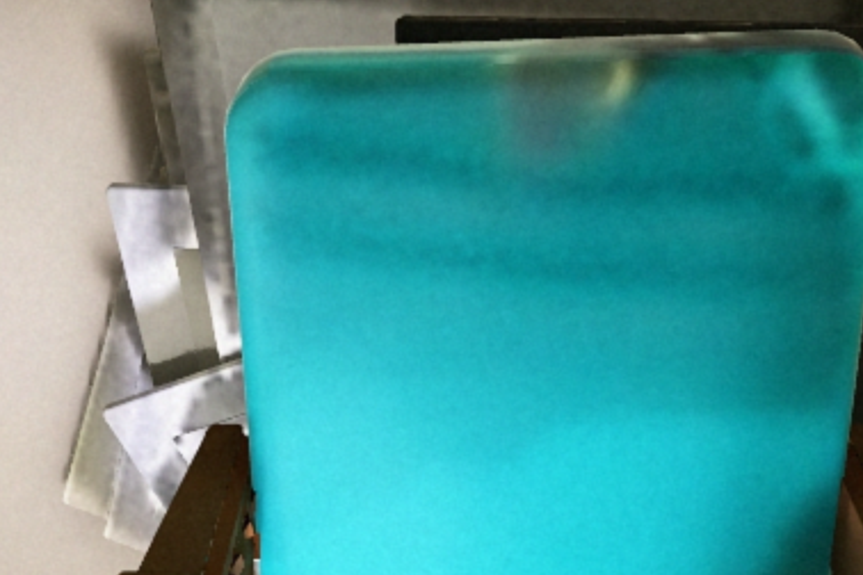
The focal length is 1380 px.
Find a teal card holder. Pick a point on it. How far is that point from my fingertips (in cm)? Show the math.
Where the fingertips would meet: pixel (542, 473), depth ≈ 17.1 cm
Teal card holder: pixel (437, 279), depth ≈ 14.6 cm
Ahead = object depth − fingertip depth = 14.6 − 17.1 = -2.5 cm
Right of the fingertips ≈ -1.3 cm
Down from the fingertips ≈ -2.3 cm
Straight-line distance = √(ahead² + right² + down²) = √((-2.5)² + (-1.3)² + (-2.3)²) = 3.6 cm
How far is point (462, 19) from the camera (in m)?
0.167
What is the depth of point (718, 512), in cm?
15.9
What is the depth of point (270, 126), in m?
0.139
